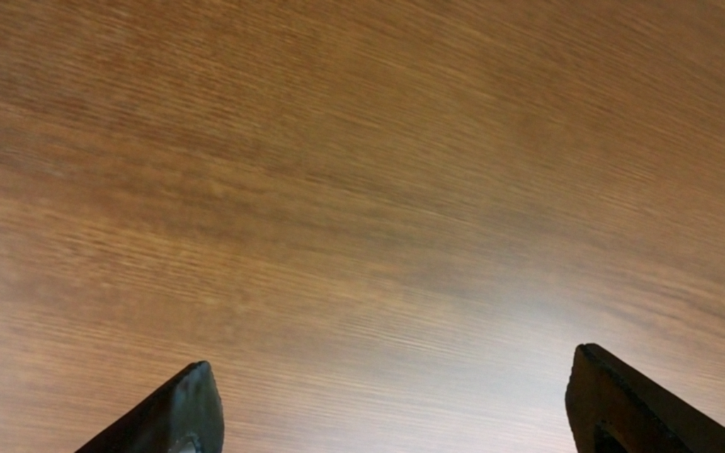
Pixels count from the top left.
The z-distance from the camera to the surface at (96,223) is 20.2 cm.
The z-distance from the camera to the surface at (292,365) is 23.8 cm.
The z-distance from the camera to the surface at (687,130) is 25.6 cm.
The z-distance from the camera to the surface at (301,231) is 22.2 cm.
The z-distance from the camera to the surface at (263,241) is 21.9 cm.
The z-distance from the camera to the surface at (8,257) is 19.7 cm.
